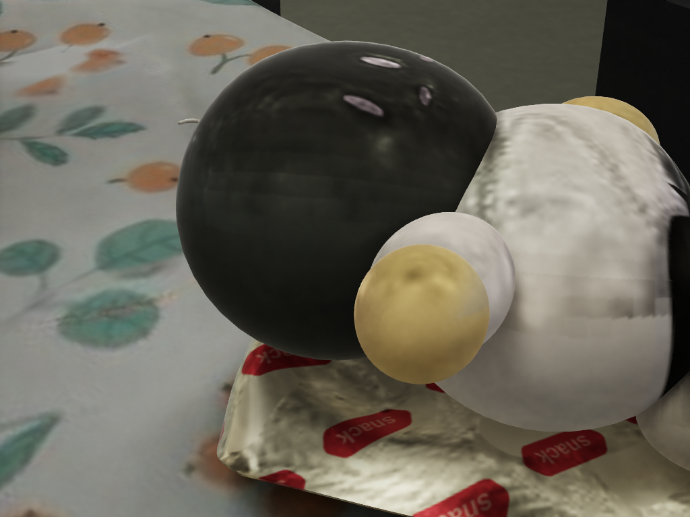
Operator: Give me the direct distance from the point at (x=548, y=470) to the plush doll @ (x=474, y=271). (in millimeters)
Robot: Straight line: 87 mm.
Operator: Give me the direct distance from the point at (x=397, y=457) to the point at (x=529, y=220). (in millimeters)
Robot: Straight line: 71 mm.
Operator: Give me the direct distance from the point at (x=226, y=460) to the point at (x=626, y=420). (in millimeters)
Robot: Straight line: 102 mm.
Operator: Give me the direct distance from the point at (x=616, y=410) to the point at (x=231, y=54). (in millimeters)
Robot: Straight line: 305 mm.
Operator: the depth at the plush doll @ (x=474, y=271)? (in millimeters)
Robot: The plush doll @ (x=474, y=271) sits about 247 mm away.
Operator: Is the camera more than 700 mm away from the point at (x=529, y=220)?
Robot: No.
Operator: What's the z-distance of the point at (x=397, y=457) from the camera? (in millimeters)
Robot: The camera is 318 mm from the point at (x=397, y=457).
